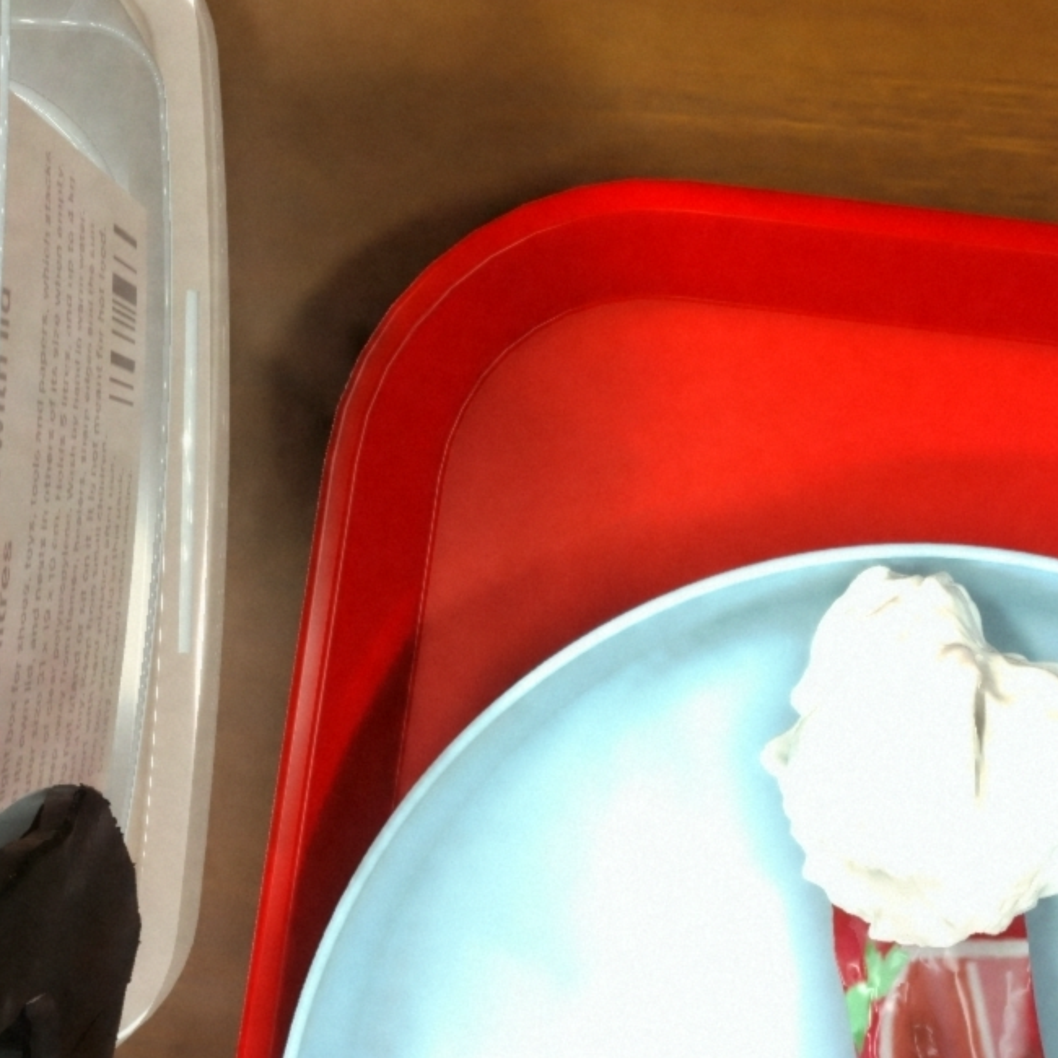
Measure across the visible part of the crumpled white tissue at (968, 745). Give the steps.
Physical span ≈ 4.5 cm
Opposite edges: (829, 900), (1045, 661)
Apparent span = sqrt((1045 - 829)^2 + (900 - 661)^2) = 322 px
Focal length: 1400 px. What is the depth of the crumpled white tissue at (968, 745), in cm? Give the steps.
Depth = focal length * physical span / apparent span = 1400 * 4.5 / 322 = 19.6 cm
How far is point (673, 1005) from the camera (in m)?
0.218
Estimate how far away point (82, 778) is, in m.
0.185
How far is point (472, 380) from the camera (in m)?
0.227
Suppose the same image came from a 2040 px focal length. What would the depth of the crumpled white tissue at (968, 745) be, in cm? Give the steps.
Depth = focal length * physical span / apparent span = 2040 * 4.5 / 322 = 28.5 cm
